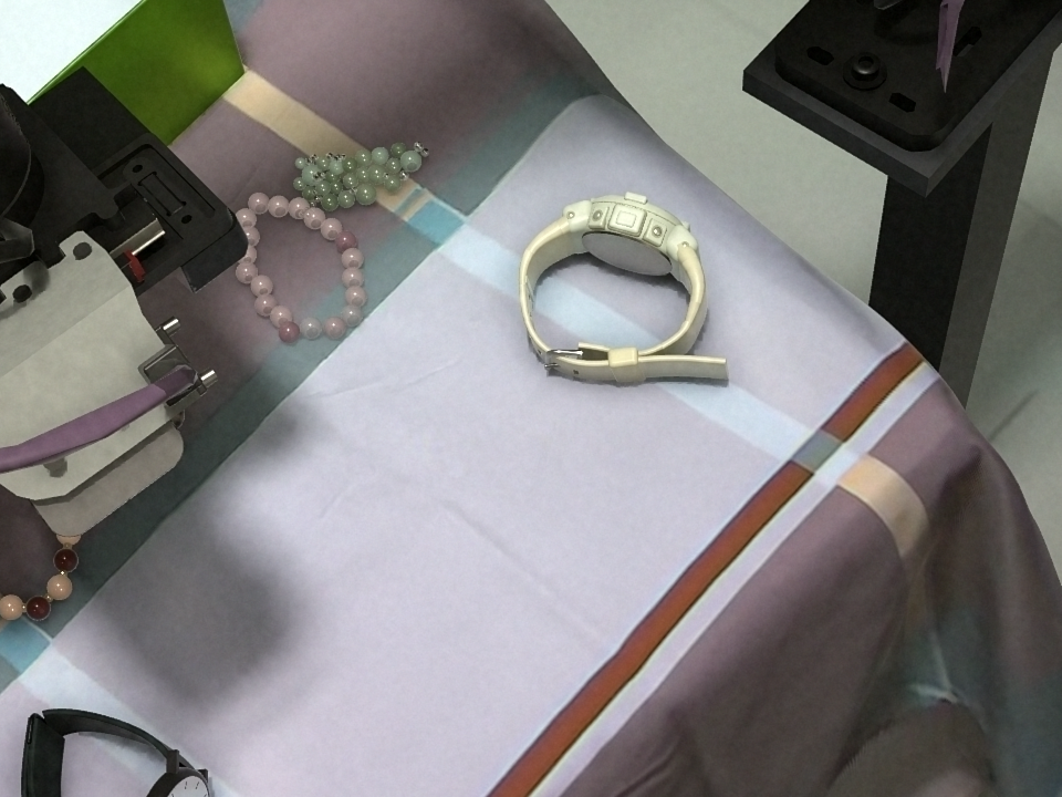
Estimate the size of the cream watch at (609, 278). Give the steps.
Actual size ≈ 6.5 cm
Opposite edges: (590, 198), (635, 381)
Size in the image = √((635 - 590)² + (381 - 198)²) = 188 px
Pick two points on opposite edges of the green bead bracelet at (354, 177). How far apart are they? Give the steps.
Actual size ≈ 4.5 cm
Opposite edges: (294, 186), (417, 169)
Size in the image = √((417 - 294)² + (186 - 169)²) = 124 px
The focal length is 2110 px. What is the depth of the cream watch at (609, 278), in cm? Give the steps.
Distance from the camera = focal length · actual size / size in the image = 2110 · 6.5 / 188 = 73.0 cm
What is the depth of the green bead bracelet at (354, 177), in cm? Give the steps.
Distance from the camera = focal length · actual size / size in the image = 2110 · 4.5 / 124 = 76.6 cm
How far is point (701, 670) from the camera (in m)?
0.669
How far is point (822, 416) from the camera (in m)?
0.701
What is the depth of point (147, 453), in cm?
55.1
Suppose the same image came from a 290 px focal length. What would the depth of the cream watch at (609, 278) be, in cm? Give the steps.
Distance from the camera = focal length · actual size / size in the image = 290 · 6.5 / 188 = 10.0 cm
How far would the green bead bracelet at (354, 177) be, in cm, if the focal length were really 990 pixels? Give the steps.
Distance from the camera = focal length · actual size / size in the image = 990 · 4.5 / 124 = 35.9 cm
